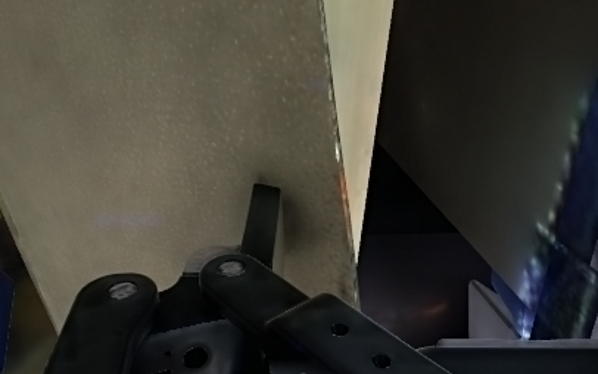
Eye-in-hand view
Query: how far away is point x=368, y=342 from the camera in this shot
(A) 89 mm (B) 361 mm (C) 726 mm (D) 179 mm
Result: (A)
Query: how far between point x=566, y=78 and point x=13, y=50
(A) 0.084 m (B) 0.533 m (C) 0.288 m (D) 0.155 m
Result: (B)
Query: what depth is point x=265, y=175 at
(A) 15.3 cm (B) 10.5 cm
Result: (A)
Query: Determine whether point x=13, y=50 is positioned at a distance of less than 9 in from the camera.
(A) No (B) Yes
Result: (B)
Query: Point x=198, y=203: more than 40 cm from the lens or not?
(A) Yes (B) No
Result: (B)
